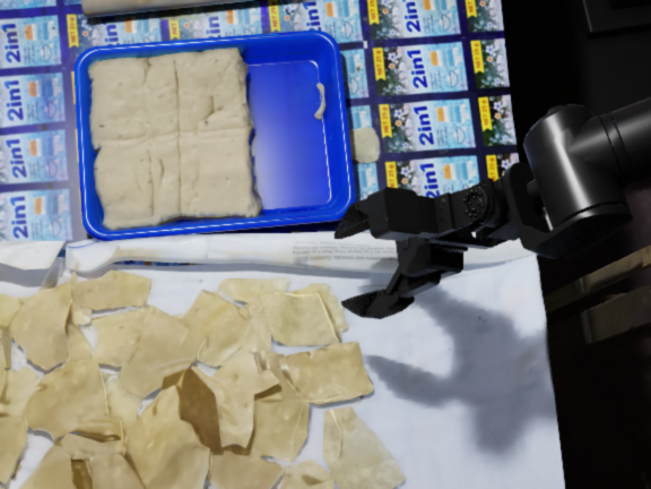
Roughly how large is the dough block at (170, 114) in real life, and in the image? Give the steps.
Real span ~ 21.3 cm
Edge pixels: (165, 54), (181, 219)
Span in the image = sqrt((181 - 165)**2 + (219 - 54)**2) = 166 px
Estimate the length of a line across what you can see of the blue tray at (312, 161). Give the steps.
Real span ~ 32.9 cm
Edge pixels: (78, 145), (347, 124)
Span in the image = sqrt((347 - 78)**2 + (145 - 124)**2) = 270 px
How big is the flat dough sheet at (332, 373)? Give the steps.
Real span ~ 9.3 cm
Edge pixels: (289, 383), (364, 366)
Span in the image = sqrt((364 - 289)**2 + (383 - 366)**2) = 77 px
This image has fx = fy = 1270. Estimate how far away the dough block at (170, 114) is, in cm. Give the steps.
Distance from the camera = focal length * real span / span in the image = 1270 * 21.3 / 166 = 163.0 cm
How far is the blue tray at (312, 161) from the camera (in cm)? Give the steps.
Distance from the camera = focal length * real span / span in the image = 1270 * 32.9 / 270 = 154.8 cm
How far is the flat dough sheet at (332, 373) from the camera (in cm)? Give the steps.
Distance from the camera = focal length * real span / span in the image = 1270 * 9.3 / 77 = 153.4 cm
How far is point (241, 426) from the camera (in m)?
1.492
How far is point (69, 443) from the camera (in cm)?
146.5
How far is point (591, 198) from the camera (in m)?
1.205
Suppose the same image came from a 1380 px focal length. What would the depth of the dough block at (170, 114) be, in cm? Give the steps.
Distance from the camera = focal length * real span / span in the image = 1380 * 21.3 / 166 = 177.1 cm
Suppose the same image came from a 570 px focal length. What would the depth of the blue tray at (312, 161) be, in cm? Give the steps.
Distance from the camera = focal length * real span / span in the image = 570 * 32.9 / 270 = 69.5 cm
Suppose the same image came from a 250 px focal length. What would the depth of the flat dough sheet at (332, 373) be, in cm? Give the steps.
Distance from the camera = focal length * real span / span in the image = 250 * 9.3 / 77 = 30.2 cm
